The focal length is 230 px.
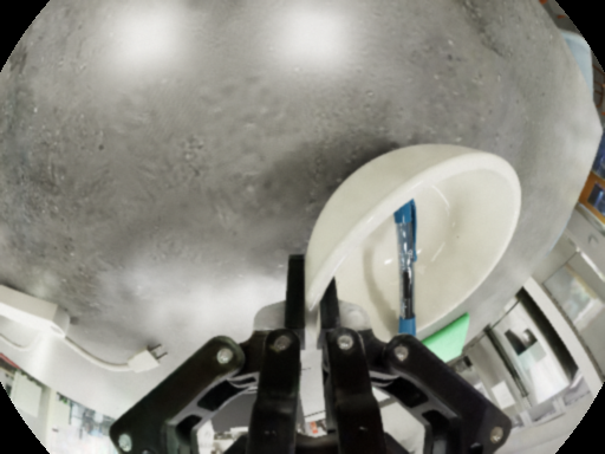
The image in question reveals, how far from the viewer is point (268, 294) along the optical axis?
197 mm

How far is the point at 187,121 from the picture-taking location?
0.101 metres

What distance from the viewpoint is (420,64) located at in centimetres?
10.5

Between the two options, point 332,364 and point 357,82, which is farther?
point 357,82

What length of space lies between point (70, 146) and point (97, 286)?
0.422ft

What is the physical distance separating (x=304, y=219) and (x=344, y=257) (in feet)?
0.286

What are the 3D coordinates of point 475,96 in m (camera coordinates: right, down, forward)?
(0.130, -0.098, 0.122)

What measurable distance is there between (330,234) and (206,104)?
88mm

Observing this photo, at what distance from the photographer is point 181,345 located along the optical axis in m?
0.226

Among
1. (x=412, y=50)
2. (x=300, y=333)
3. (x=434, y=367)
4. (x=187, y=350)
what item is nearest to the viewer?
(x=434, y=367)

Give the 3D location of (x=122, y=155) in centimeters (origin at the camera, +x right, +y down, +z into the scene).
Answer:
(-10.1, -4.0, 10.0)

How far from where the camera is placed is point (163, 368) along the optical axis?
26.1 cm

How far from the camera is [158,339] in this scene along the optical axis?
21.1 cm

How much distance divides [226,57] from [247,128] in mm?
40

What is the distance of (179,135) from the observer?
0.342 ft

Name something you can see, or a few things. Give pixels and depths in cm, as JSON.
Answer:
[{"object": "white power strip", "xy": [54, 320], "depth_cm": 13.2}, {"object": "blue pen", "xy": [405, 235], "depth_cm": 12.1}]

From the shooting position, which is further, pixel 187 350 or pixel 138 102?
pixel 187 350

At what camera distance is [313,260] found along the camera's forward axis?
0.274 ft
